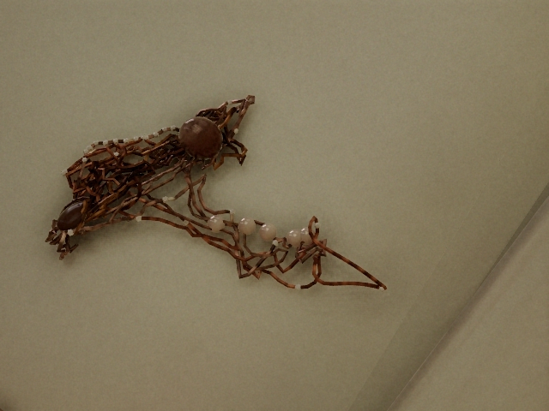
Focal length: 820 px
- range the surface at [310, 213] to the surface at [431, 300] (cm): 4.1
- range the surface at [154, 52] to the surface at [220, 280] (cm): 7.1
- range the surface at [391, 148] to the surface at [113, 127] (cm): 8.0
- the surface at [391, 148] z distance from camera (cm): 23.4
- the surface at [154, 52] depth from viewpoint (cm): 24.1
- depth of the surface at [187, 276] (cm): 22.2
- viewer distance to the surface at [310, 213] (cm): 22.8
